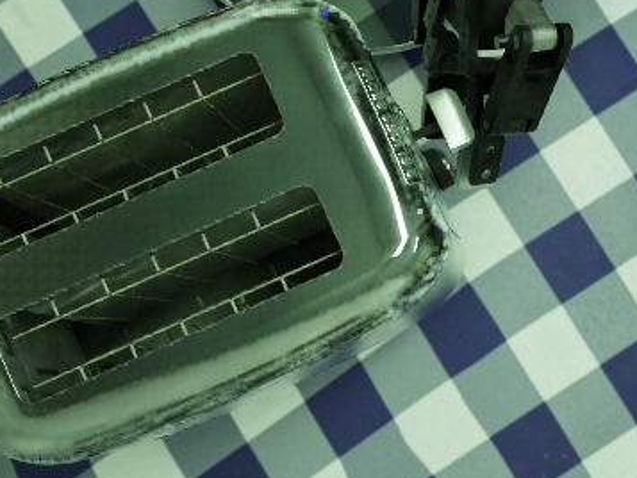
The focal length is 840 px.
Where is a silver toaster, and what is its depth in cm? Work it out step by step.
Location: (286, 182)
Endpoints: (123, 46), (272, 394)
Size in pixels = √((272 - 123)² + (394 - 46)²) = 379 px
Actual size ≈ 15.1 cm
Distance = focal length · actual size / size in pixels = 840 · 15.1 / 379 = 33.5 cm
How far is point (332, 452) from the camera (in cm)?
50.8
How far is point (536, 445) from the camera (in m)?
0.509
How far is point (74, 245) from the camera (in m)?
0.326
